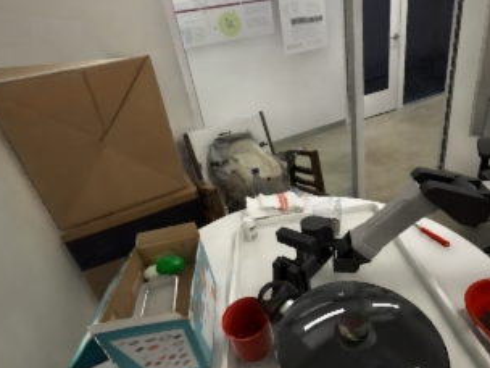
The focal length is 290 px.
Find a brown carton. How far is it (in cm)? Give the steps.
Location: (83, 125)
Edge pixels: (59, 63), (109, 212)
Size in pixels = sqrt((109 - 59)^2 + (212 - 63)^2) = 157 px
Physical size: about 57.5 cm
Depth = focal length * physical size / size in pixels = 290 * 57.5 / 157 = 106.2 cm
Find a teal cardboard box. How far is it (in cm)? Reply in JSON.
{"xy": [139, 359], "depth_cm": 52.8}
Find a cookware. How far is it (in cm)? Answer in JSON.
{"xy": [361, 363], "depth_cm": 39.8}
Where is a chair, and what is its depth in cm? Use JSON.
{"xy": [250, 123], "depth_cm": 158.7}
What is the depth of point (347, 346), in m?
0.42
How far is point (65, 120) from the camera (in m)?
1.05
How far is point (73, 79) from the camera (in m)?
1.00
